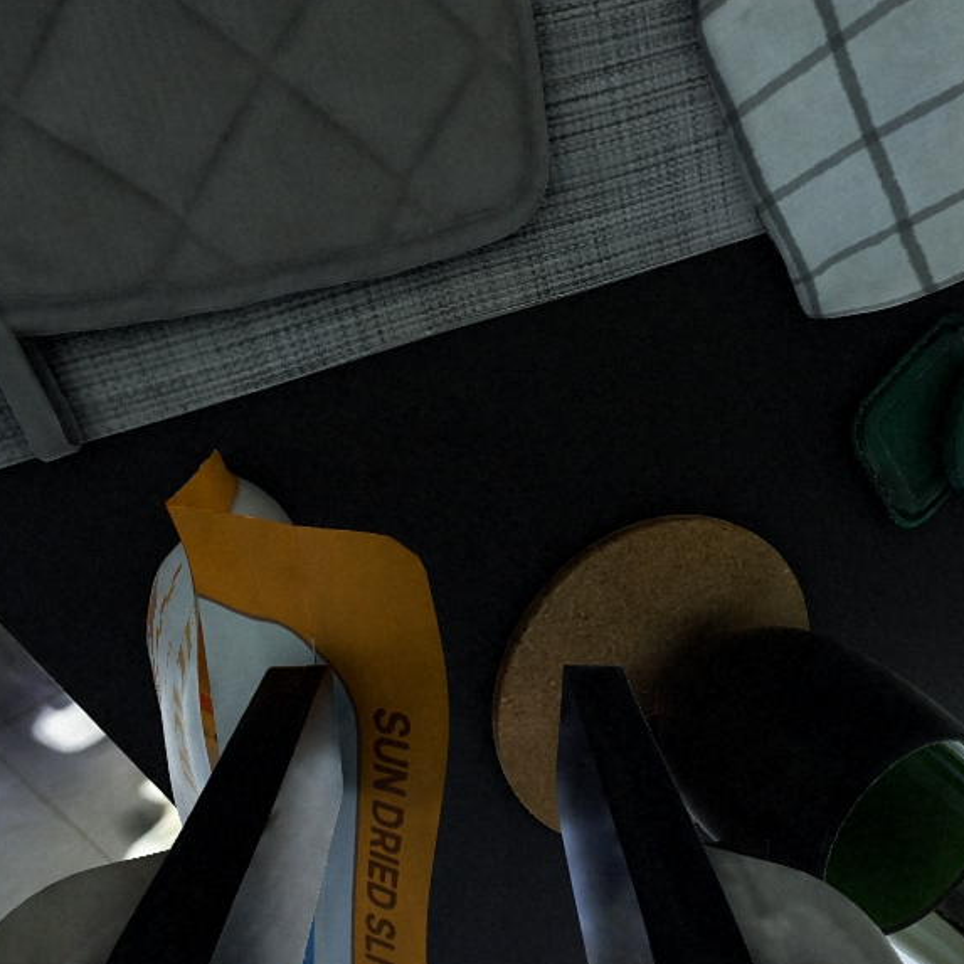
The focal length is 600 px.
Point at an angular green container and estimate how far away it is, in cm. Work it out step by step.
Pixel: (907, 460)
Endpoints: (889, 514), (928, 328)
Size in the image = √((928 − 889)² + (514 − 328)²) = 190 px
Physical size ≈ 9.6 cm
Distance = focal length × physical size ÷ size in the image = 600 × 9.6 ÷ 190 = 30.3 cm
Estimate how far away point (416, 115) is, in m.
0.20
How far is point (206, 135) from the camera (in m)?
0.19
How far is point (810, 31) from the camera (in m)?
0.22
